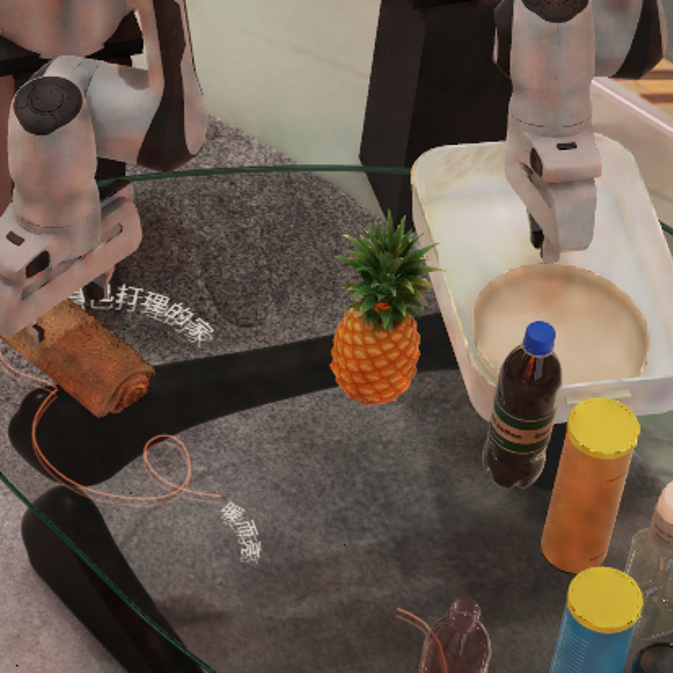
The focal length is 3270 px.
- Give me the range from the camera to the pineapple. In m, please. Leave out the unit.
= 3.37
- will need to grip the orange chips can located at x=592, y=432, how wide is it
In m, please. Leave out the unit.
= 0.07
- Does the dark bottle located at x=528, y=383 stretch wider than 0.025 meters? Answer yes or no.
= Yes
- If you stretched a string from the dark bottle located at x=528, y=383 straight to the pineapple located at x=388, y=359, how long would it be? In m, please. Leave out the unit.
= 0.18
